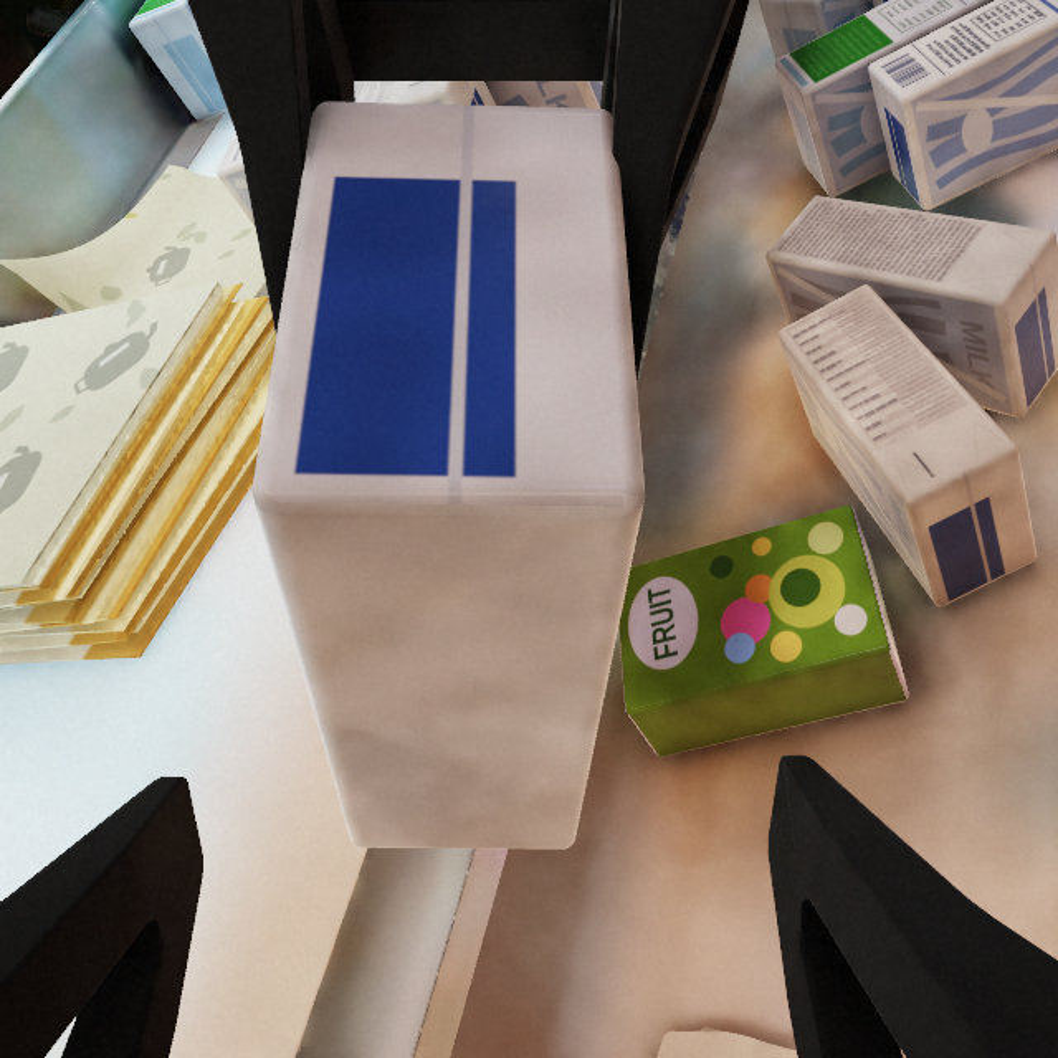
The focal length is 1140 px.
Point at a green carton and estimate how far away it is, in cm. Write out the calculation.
Location: (824, 633)
Edges: (621, 672), (882, 601)
Size in the image = sqrt((882 - 621)^2 + (672 - 601)^2) = 270 px
Actual size ≈ 9.2 cm
Distance = focal length * actual size / size in the image = 1140 * 9.2 / 270 = 38.8 cm
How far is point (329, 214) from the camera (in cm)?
13.2
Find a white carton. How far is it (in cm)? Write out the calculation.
Location: (410, 394)
Edges: (254, 474), (643, 474)
Size in the image = 643 - 254 = 389 px
Actual size ≈ 3.8 cm
Distance = focal length * actual size / size in the image = 1140 * 3.8 / 389 = 11.1 cm
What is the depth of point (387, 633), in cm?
13.3
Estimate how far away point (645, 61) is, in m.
0.14
